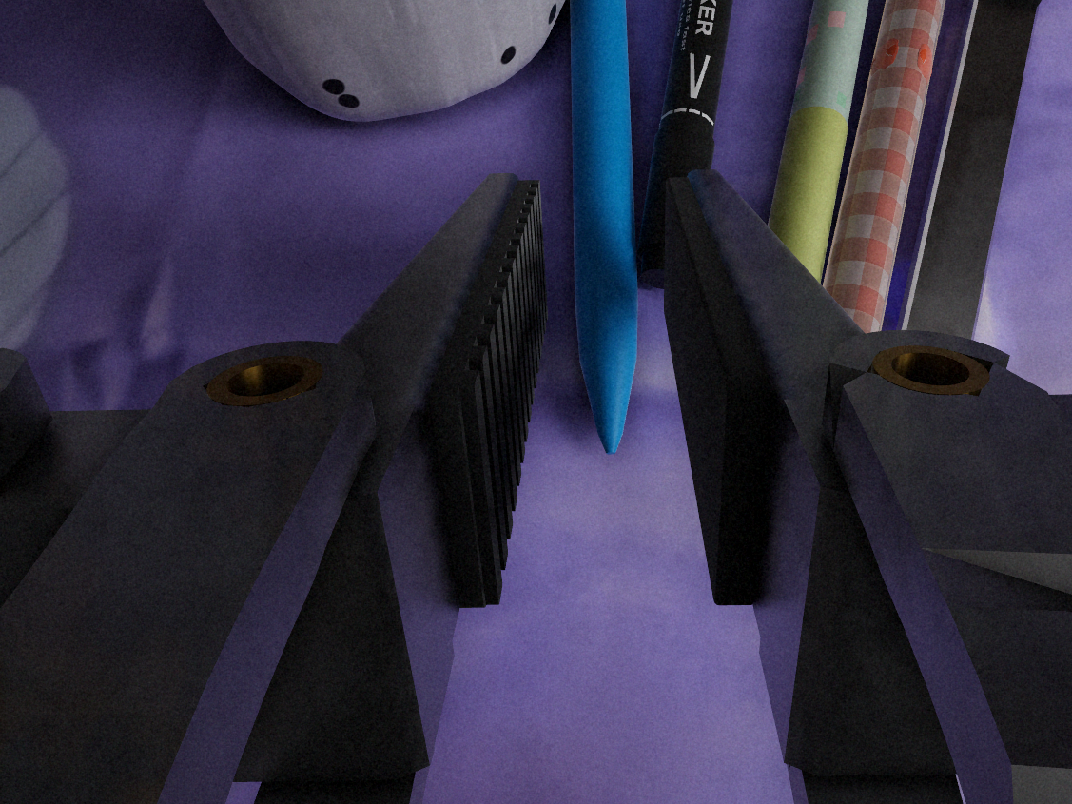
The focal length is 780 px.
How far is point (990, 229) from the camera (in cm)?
12.8
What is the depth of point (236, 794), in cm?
10.9
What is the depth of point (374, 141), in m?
0.14
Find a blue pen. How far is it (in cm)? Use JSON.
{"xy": [611, 380], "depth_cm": 11.8}
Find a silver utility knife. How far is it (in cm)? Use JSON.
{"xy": [967, 218], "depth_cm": 12.9}
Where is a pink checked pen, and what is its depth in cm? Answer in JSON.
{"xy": [878, 196], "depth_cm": 12.5}
